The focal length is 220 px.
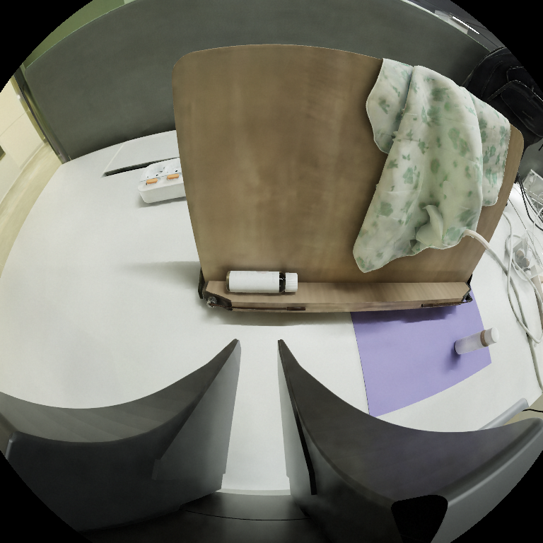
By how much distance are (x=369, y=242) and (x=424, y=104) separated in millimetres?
142

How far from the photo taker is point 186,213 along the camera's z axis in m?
0.35

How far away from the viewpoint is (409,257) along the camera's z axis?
237mm

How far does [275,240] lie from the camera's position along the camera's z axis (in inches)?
8.98

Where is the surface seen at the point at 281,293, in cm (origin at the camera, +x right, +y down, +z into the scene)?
(1.2, 2.4, 25.1)

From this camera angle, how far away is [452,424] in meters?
0.19

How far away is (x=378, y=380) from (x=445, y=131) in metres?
0.28

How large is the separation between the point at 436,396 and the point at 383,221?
0.838 feet

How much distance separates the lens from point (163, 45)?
0.908ft

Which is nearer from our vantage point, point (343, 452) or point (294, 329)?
point (343, 452)

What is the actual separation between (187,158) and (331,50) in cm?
15.3

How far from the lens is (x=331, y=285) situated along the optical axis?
10.31 inches

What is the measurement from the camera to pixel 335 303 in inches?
9.42

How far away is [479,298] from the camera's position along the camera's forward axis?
281 millimetres

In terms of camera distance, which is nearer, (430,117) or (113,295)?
(430,117)

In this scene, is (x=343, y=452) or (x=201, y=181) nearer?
(x=343, y=452)

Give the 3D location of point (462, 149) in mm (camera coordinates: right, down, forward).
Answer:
(151, -97, 113)
